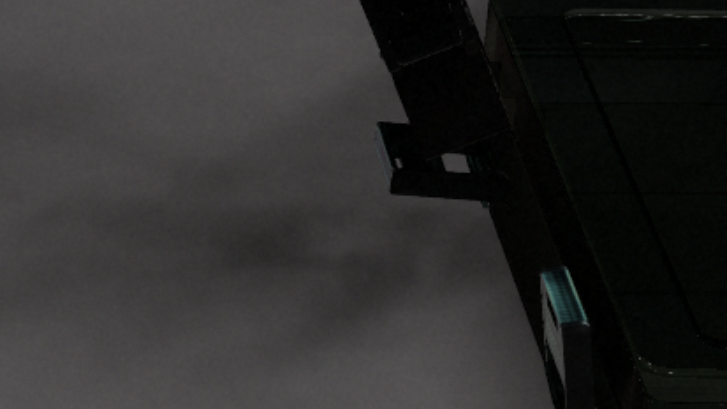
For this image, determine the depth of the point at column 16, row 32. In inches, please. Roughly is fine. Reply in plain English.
48 inches, roughly.

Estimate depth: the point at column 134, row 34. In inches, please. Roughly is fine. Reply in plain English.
The depth is 48 inches.

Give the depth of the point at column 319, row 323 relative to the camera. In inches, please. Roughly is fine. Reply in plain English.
Looks like 42 inches.

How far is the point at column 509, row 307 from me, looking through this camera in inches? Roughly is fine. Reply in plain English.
That's 43 inches.

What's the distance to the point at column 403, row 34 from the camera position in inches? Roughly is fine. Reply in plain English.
41 inches or so.

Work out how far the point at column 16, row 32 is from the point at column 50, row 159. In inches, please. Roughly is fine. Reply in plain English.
Best guess: 3 inches.

